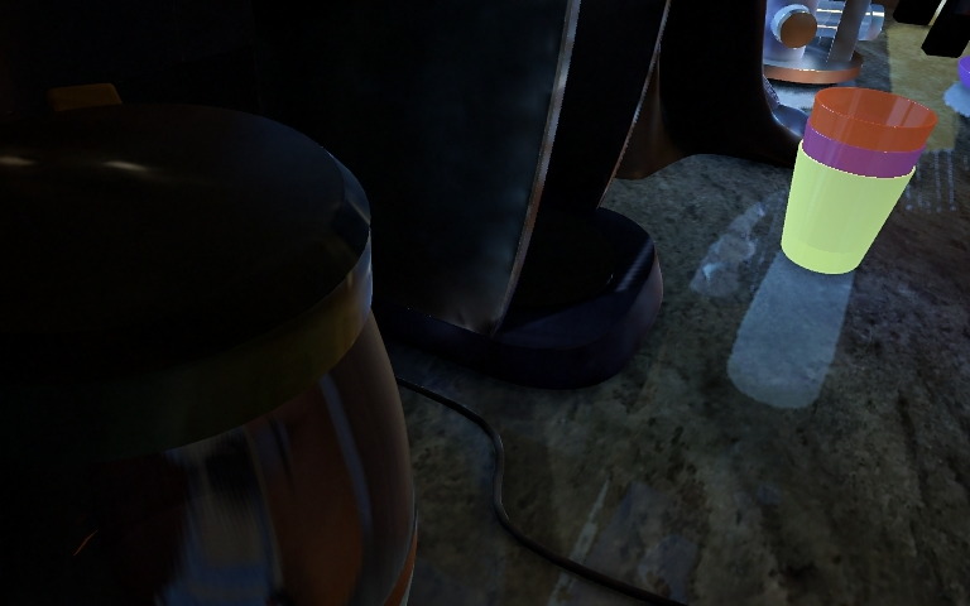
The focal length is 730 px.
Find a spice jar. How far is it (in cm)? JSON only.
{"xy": [798, 25], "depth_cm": 86.5}
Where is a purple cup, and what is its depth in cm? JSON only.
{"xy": [888, 163], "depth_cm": 47.5}
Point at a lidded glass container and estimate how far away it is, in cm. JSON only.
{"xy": [120, 205], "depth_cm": 18.1}
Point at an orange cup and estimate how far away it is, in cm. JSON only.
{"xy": [897, 119], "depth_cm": 51.5}
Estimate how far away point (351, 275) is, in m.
0.19
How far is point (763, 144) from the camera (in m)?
0.68
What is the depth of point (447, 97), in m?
0.34
